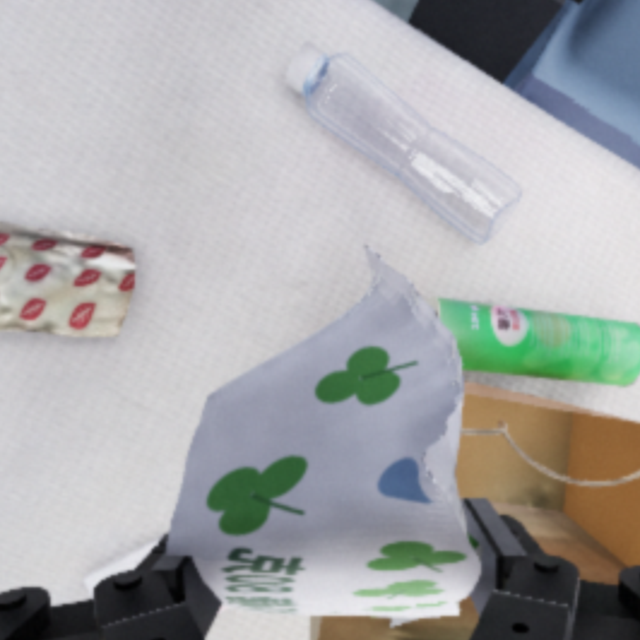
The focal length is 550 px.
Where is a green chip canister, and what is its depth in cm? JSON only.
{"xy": [595, 342], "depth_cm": 51.0}
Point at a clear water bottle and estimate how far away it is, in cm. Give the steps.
Location: (451, 191)
Edges: (310, 71), (506, 221)
Apparent span = √((506 − 310)² + (221 − 71)²) = 247 px
True span ≈ 21.4 cm
Distance = focal length × true span ÷ apparent span = 550 × 21.4 ÷ 247 = 47.7 cm
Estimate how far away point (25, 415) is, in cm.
48.8
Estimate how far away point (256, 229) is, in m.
0.519
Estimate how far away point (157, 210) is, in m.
0.504
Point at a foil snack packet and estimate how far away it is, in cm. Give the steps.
Location: (61, 299)
Edges: (36, 331), (50, 229)
Apparent span = √((50 − 36)² + (331 − 229)²) = 103 px
True span ≈ 9.1 cm
Distance = focal length × true span ÷ apparent span = 550 × 9.1 ÷ 103 = 48.6 cm
